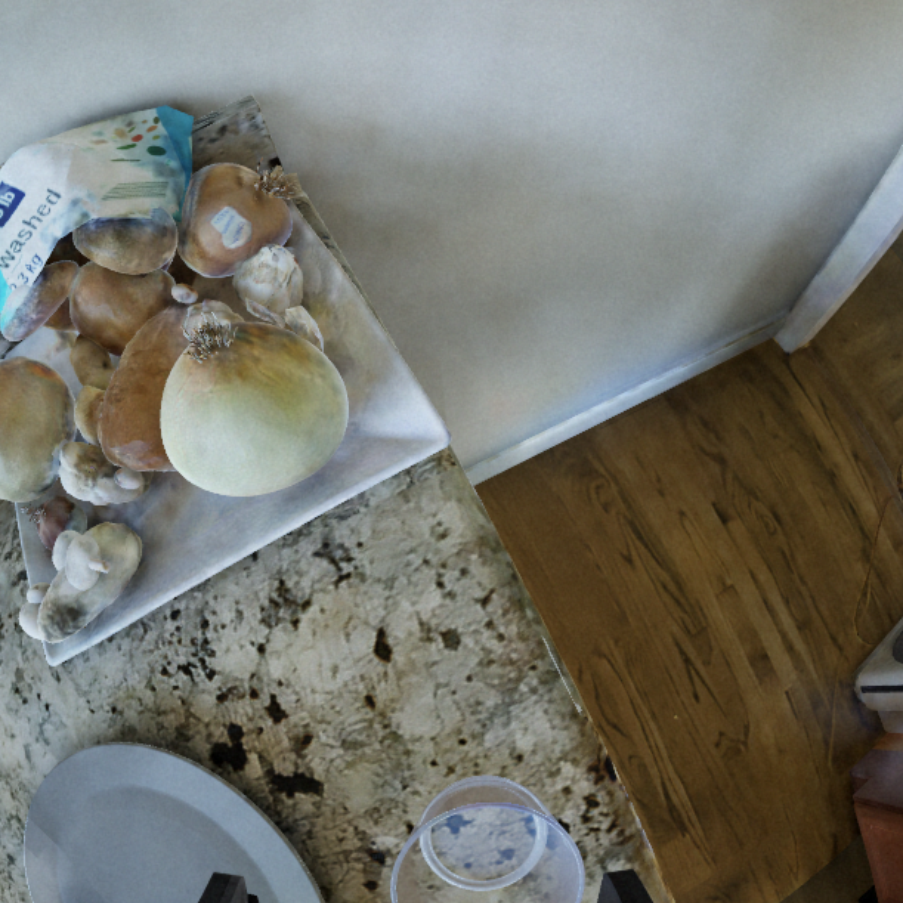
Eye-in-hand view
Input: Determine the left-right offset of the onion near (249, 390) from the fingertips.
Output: 2.8 inches to the left to line up with the onion near (249, 390).
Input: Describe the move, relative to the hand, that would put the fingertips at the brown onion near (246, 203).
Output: About 4.1 inches to the left, 11.3 inches up and 6.3 inches forward.
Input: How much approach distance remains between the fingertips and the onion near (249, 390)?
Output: I'd say 3.8 inches.
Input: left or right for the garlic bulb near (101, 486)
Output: The answer is left.
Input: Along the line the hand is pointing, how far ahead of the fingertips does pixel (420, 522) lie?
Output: About 6.7 inches.
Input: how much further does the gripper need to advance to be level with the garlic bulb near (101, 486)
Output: 5.9 inches in the pointing direction.
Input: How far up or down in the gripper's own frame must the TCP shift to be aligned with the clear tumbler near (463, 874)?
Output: The TCP, moving up or down in the tool frame to center on the clear tumbler near (463, 874), needs to go 3.5 inches down.
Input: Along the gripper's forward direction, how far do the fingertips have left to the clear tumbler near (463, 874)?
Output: Approx. 4.3 inches.
